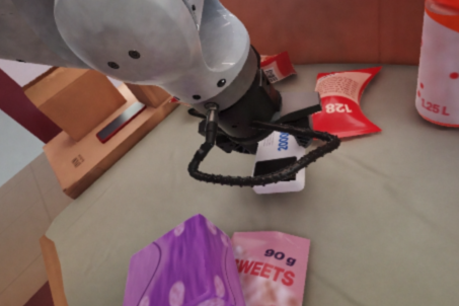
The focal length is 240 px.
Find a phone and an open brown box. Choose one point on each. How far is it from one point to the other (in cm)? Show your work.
Phone: at (123, 123), depth ≈ 69.2 cm
Open brown box: at (60, 86), depth ≈ 70.0 cm
Gap in the image plane ≈ 21.2 cm
Depth gap = 70.0 - 69.2 = 0.8 cm
Distance = √(gap in the image plane² + depth gap²) = √(21.2² + 0.8²) = 21.2 cm
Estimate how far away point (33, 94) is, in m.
0.678
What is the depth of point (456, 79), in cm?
27.0
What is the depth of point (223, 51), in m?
0.182
